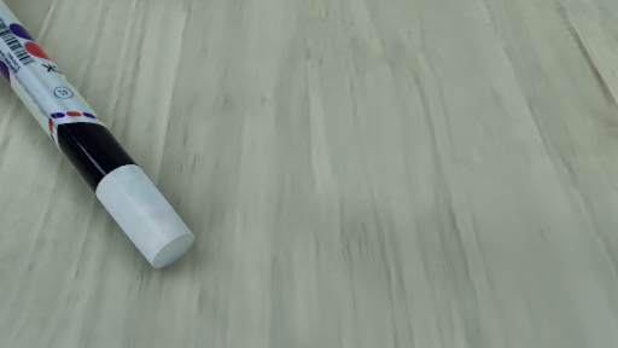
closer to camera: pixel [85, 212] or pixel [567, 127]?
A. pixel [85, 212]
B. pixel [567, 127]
A. pixel [85, 212]
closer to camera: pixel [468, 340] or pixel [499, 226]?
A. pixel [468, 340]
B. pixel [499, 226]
A. pixel [468, 340]
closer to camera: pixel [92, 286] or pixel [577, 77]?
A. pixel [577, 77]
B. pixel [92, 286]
B. pixel [92, 286]
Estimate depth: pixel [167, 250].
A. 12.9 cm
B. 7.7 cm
A. 12.9 cm
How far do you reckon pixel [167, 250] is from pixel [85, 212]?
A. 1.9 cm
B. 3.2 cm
B. 3.2 cm
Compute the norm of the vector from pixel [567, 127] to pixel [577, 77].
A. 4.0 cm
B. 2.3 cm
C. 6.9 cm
A. 4.0 cm
